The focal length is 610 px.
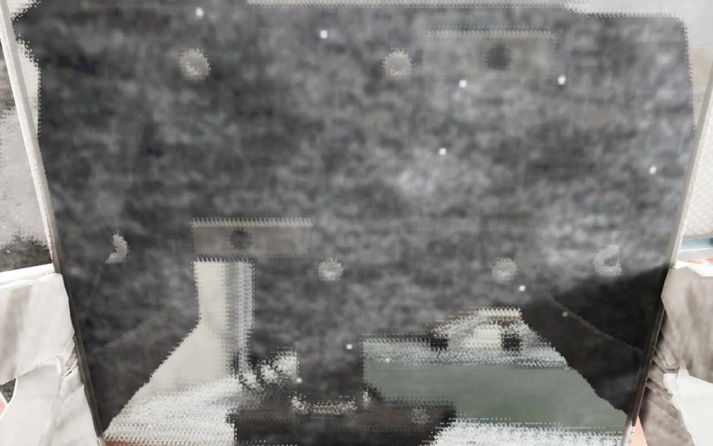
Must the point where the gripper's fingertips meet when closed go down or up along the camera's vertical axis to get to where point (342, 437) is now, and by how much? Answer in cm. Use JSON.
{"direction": "down", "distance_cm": 1.7}

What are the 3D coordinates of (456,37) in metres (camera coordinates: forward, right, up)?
(0.059, 0.010, 0.018)

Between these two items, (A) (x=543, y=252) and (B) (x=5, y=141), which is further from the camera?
(B) (x=5, y=141)

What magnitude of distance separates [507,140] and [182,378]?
0.158ft

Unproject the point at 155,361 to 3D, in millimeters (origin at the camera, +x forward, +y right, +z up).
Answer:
(75, -25, -17)

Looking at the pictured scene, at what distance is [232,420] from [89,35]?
4.9cm

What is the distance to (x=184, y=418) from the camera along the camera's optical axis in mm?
79

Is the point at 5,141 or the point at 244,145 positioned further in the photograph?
the point at 5,141

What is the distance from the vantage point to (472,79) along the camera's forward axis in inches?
2.38

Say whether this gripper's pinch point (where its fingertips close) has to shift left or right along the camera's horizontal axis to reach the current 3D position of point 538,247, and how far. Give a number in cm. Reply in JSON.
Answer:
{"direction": "right", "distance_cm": 1.9}

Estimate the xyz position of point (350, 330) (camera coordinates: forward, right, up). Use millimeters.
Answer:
(73, -1, -13)

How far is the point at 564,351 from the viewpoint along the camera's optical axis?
74 mm

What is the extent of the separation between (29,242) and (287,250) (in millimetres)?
122

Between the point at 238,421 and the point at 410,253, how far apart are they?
0.032 m

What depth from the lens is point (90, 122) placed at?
0.062 m

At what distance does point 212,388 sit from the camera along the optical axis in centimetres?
7.7

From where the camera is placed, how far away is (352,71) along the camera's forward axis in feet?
0.198

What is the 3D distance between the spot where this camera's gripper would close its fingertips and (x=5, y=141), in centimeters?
11.4

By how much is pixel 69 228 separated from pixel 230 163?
0.78 inches

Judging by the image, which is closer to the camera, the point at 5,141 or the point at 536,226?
the point at 536,226

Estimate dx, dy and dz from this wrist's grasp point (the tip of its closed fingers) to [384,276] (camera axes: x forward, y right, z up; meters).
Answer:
(-0.015, 0.002, 0.005)

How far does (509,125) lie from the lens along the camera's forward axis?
0.063 meters

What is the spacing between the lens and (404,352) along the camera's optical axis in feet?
0.244

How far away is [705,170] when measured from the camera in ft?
0.799
